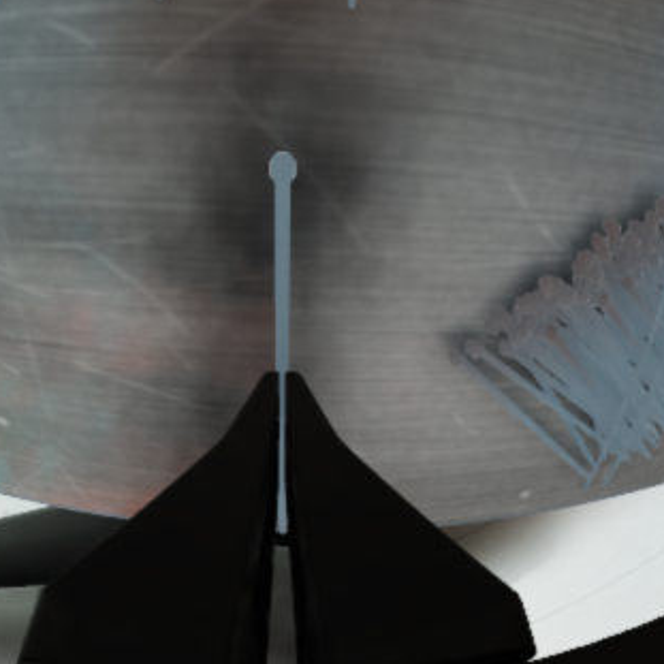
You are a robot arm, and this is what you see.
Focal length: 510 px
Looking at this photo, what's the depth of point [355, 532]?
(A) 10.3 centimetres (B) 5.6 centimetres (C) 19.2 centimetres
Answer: (B)
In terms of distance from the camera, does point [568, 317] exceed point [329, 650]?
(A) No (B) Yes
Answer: (B)
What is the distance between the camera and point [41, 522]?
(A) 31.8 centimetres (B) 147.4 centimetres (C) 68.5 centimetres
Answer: (A)
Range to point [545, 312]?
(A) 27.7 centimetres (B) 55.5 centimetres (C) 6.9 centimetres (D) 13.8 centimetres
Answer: (D)
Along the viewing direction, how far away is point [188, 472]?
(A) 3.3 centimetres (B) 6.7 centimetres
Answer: (B)
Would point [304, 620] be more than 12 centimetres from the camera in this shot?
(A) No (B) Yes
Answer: (A)
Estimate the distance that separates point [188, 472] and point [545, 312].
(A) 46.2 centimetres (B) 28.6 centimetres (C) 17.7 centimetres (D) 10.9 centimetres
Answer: (D)
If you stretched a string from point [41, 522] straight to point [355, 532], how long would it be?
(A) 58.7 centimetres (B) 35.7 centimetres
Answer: (B)
